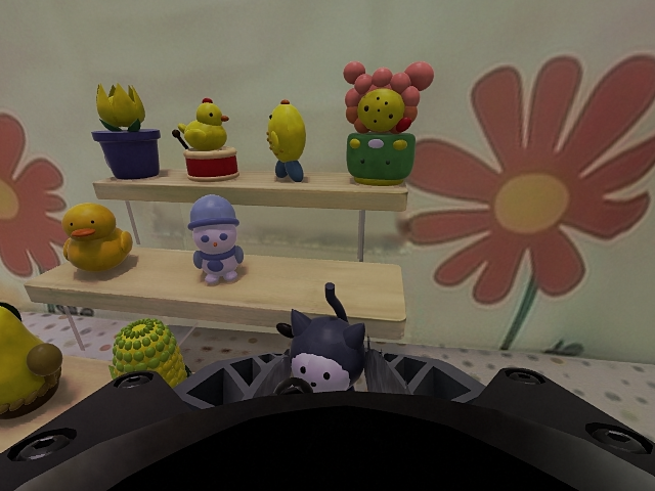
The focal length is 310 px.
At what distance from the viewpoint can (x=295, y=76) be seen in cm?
20.8

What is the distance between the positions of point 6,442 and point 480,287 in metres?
0.27

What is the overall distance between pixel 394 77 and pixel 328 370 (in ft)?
0.48

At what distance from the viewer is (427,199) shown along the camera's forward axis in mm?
224

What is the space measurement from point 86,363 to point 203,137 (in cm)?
14.2

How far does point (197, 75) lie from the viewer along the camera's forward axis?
0.22 metres

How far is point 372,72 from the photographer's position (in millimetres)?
196

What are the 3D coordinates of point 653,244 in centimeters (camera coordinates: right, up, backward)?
(23.4, 0.0, -22.4)

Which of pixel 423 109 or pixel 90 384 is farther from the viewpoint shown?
pixel 423 109

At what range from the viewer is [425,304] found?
248 millimetres

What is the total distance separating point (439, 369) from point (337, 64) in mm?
191

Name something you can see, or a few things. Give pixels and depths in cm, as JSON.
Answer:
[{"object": "potted tulip figurine", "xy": [120, 146], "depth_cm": 19.7}, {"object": "yellow chick figurine", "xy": [214, 165], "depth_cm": 19.4}, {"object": "yellow fish figurine", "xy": [281, 119], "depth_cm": 18.1}, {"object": "yellow duck figurine", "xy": [99, 255], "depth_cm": 16.3}, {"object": "colorful figurine", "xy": [374, 152], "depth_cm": 17.6}]

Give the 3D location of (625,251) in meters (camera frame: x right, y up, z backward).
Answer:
(0.215, -0.004, -0.225)

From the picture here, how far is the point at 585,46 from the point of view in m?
0.17

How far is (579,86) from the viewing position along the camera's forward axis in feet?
0.59

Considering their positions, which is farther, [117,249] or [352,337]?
[117,249]

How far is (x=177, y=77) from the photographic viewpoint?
22.0 centimetres

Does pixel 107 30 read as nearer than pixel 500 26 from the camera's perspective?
No
